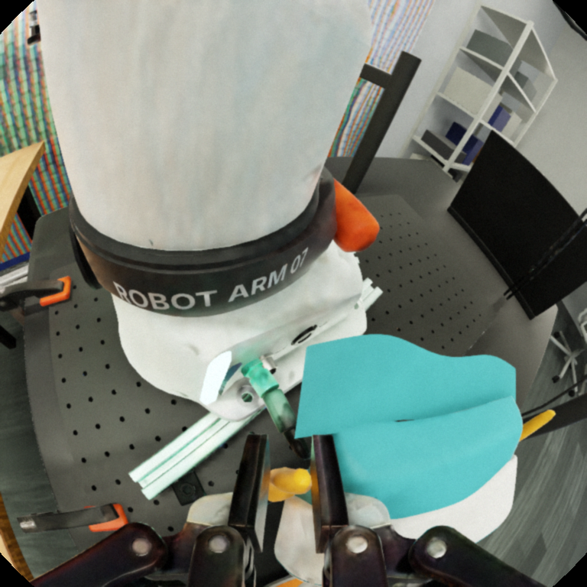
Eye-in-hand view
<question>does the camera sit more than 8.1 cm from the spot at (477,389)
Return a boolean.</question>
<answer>True</answer>
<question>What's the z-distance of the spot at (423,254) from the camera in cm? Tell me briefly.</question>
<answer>The spot at (423,254) sits 40.3 cm from the camera.</answer>
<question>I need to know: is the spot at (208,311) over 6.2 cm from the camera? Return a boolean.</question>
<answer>True</answer>
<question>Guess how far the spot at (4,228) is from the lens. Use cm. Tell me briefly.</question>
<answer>The spot at (4,228) sits 24.7 cm from the camera.</answer>
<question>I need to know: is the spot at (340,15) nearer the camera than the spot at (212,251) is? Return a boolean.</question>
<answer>True</answer>
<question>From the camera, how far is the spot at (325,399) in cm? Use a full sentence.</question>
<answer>The range from the camera to the spot at (325,399) is 10.2 cm.</answer>
